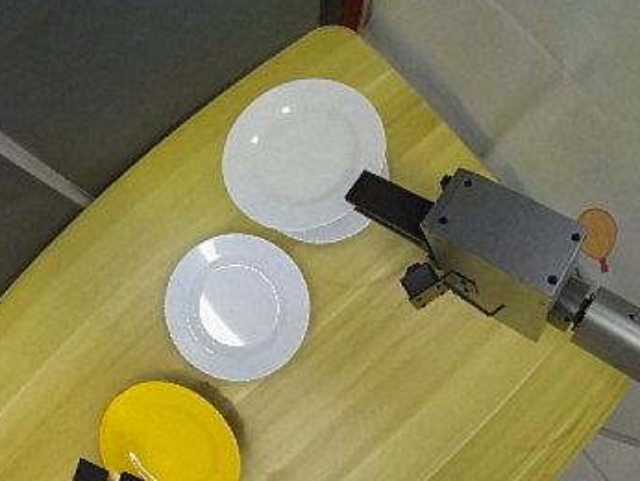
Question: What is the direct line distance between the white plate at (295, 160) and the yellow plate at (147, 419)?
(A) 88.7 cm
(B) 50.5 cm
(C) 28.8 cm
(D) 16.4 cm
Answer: (C) 28.8 cm

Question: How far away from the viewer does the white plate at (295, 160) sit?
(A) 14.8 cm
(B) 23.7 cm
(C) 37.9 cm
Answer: (C) 37.9 cm

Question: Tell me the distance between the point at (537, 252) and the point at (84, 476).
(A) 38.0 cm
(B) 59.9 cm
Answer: (A) 38.0 cm

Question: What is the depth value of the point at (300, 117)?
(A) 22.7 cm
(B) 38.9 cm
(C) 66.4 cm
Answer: (B) 38.9 cm

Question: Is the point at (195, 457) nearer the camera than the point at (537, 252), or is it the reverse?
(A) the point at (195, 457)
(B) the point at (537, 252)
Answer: (B) the point at (537, 252)

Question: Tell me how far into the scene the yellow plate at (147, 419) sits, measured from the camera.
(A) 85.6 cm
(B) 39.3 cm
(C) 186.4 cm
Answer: (B) 39.3 cm

